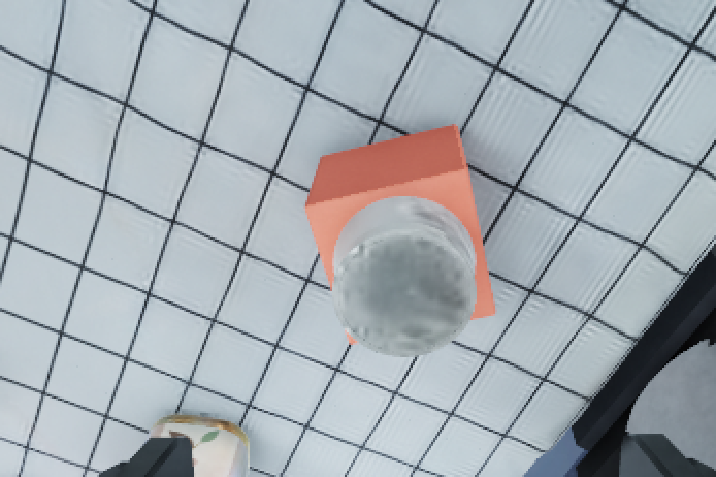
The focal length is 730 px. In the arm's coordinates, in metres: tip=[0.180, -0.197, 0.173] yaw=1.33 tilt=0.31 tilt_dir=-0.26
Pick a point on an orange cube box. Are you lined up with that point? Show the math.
Orange cube box: pixel (409, 168)
Where the gripper would land: (406, 135)
Error right in the image: about 0.002 m
Error up in the image: about 0.000 m
Image right, in the arm's axes = (cos(yaw), sin(yaw)) = (cos(1.33), sin(1.33)) = (0.238, 0.971)
Image up, in the arm's axes = (-sin(yaw), cos(yaw)) = (-0.971, 0.238)
Move = error right * image right + error up * image up = 0.002 * (0.238, 0.971) + 0.000 * (-0.971, 0.238) = (0.000, 0.002) m
Goal = tip + move = (0.180, -0.197) + (0.000, 0.002) = (0.180, -0.195) m
Distance to move = sqrt(0.000^2 + 0.002^2) = 0.002 m
Lined up (within 0.02 m)? 0.002 < 0.02, so yes
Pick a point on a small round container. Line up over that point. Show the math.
Small round container: pixel (384, 211)
Where the gripper would land: (406, 135)
Error right in the image: about -0.009 m
Error up in the image: about -0.007 m
Image right, in the arm's axes = (cos(yaw), sin(yaw)) = (cos(1.33), sin(1.33)) = (0.238, 0.971)
Image up, in the arm's axes = (-sin(yaw), cos(yaw)) = (-0.971, 0.238)
Move = error right * image right + error up * image up = -0.009 * (0.238, 0.971) + (-0.007) * (-0.971, 0.238) = (0.005, -0.010) m
Goal = tip + move = (0.180, -0.197) + (0.005, -0.010) = (0.185, -0.207) m
Distance to move = sqrt(0.005^2 + (-0.010)^2) = 0.011 m
Lined up before moving (within 0.02 m)? 0.011 < 0.02, so yes
